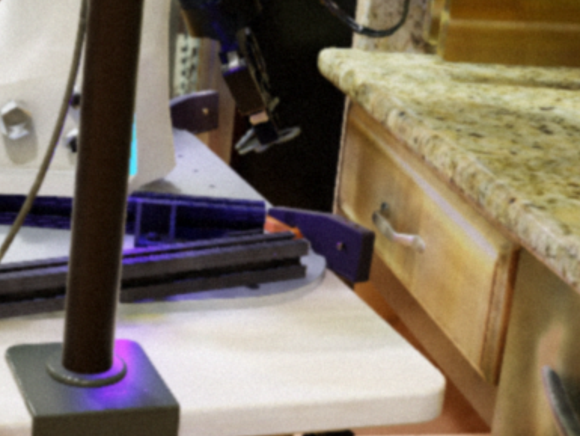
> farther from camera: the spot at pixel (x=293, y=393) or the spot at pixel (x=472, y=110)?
The spot at pixel (x=472, y=110).
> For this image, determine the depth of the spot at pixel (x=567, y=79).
1.54 m.
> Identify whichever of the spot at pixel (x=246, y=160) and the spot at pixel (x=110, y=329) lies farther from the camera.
The spot at pixel (x=246, y=160).
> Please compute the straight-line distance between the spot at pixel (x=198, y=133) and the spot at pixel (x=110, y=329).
0.51 m.
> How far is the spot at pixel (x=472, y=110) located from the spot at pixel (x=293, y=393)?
0.66 m.
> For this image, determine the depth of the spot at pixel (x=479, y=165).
1.17 m.
